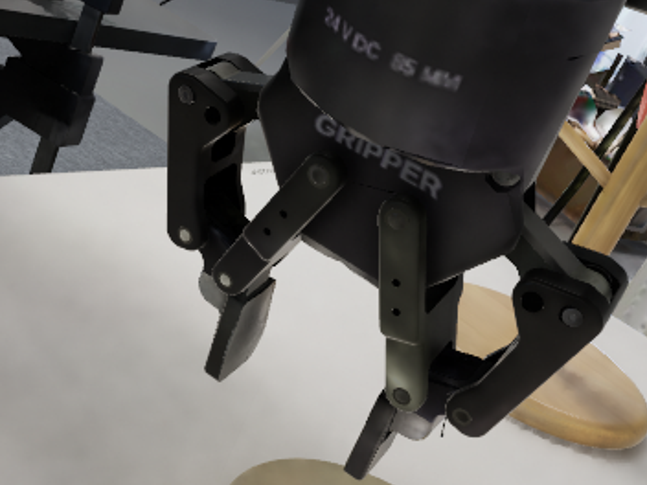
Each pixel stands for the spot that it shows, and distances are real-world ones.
<question>Distance between point column 454, row 315 and point column 37, row 346 please</question>
<answer>They're about 20.7 cm apart.</answer>
<question>how far between point column 407, row 248 and point column 83, row 309</question>
<answer>The distance is about 24.5 cm.</answer>
<question>From where the camera sits, does point column 390, row 206 lie nearer than point column 83, row 309?</question>
<answer>Yes.</answer>
<question>What's the camera depth reading for point column 399, row 225?</question>
<answer>25.3 cm.</answer>
<question>Would you say point column 65, row 315 sits under 100 cm away from the camera?</question>
<answer>Yes.</answer>
<question>Please compute the straight-line distance between point column 399, row 225 and point column 390, row 206.</question>
<answer>About 0.5 cm apart.</answer>
<question>Point column 454, row 315: more than 10 cm from the lens or not?</question>
<answer>Yes.</answer>
